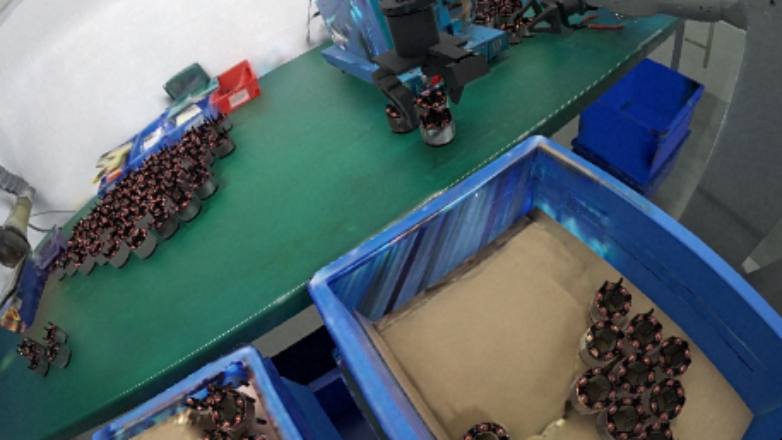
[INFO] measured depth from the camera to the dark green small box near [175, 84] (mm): 762
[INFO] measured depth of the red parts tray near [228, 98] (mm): 786
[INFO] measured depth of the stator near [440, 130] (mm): 426
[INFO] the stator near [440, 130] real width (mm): 49
